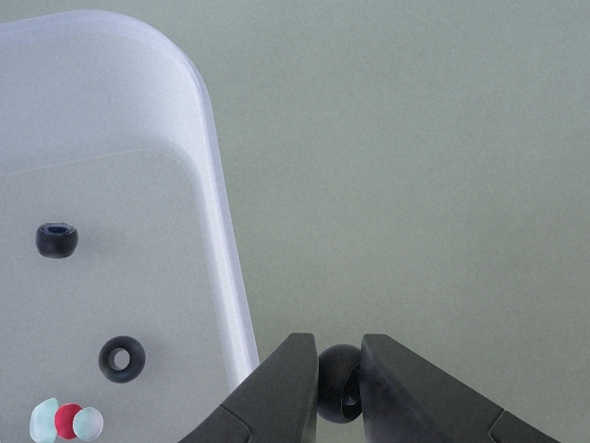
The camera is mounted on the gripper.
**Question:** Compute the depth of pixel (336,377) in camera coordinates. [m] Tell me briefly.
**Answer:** 0.106m.

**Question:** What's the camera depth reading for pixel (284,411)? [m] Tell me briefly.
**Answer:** Close to 0.074m.

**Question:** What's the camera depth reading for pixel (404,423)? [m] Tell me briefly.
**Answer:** Roughly 0.081m from the viewpoint.

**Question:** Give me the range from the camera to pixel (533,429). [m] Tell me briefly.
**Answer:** 0.071m.

